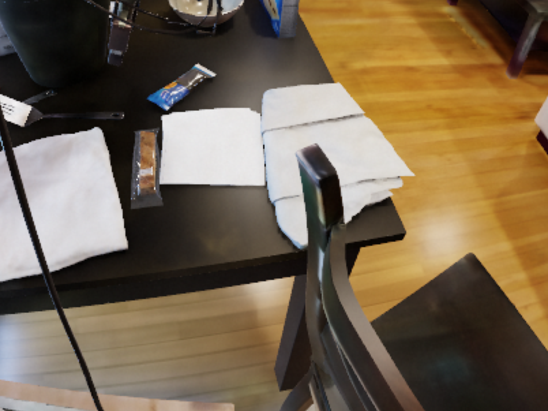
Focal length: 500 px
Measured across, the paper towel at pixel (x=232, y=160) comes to 16.7 cm.
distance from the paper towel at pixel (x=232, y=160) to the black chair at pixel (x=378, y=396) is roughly 49.8 cm
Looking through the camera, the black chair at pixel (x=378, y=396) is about 37.4 cm away.
